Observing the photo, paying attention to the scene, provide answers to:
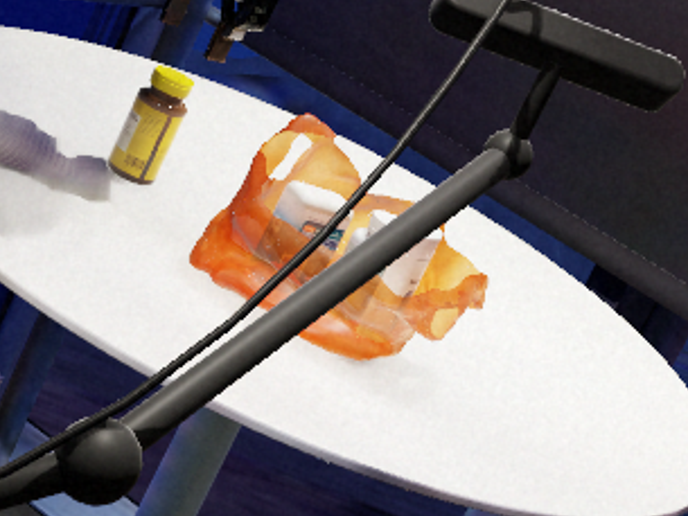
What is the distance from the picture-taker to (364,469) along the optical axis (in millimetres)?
1496

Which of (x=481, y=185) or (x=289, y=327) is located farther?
(x=481, y=185)

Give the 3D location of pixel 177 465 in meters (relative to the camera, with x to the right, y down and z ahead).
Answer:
(-0.167, 0.207, 1.965)

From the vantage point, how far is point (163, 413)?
1.070m

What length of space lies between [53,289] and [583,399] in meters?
0.577

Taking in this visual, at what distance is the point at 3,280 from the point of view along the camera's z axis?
1.515 metres

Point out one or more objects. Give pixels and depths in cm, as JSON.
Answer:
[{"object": "brown bottle", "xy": [129, 149], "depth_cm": 182.6}]

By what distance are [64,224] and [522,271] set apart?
0.669 meters

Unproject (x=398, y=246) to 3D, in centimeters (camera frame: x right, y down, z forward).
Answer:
(3.3, -0.7, 120.5)

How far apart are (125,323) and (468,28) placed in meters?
0.416

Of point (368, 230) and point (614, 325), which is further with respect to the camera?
point (614, 325)

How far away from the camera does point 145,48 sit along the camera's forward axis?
3257 millimetres

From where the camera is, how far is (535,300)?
2.090 meters

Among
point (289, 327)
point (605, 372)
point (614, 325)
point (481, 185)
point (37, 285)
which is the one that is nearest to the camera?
point (289, 327)

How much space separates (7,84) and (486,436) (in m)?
0.622

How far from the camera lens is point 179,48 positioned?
320.7cm

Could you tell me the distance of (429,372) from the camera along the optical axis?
1.739 meters

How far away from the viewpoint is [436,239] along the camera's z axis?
1.682m
